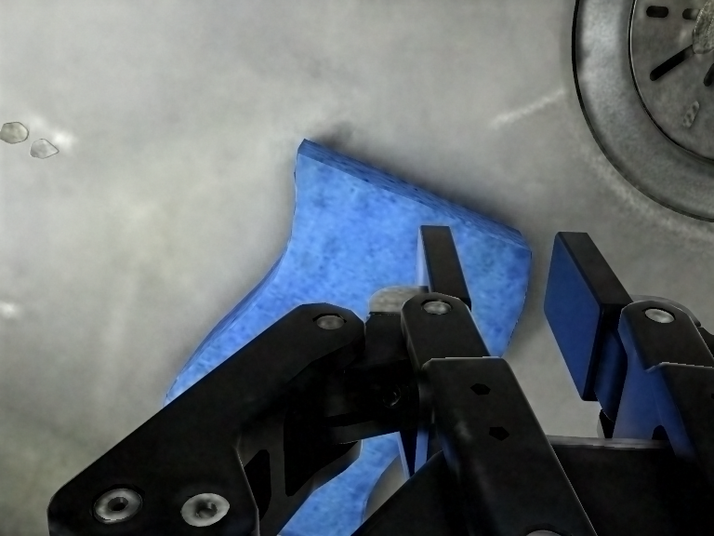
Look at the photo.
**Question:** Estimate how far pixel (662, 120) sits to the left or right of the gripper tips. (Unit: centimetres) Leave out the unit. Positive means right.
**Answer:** +5.6

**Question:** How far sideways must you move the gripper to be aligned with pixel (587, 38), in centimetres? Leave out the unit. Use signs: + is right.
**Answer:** +3.0

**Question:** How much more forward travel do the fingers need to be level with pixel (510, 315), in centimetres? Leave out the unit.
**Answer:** 2.3

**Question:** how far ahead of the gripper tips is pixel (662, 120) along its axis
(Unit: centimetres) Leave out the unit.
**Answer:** 6.0

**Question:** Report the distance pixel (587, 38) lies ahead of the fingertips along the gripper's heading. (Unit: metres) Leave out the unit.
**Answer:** 0.058

